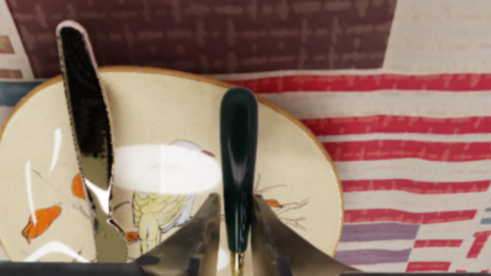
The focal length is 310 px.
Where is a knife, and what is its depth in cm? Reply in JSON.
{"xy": [78, 59], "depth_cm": 12.6}
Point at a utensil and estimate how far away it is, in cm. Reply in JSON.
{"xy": [233, 115], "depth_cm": 11.3}
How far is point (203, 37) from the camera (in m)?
0.151
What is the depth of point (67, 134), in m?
0.160
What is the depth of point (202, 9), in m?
0.145
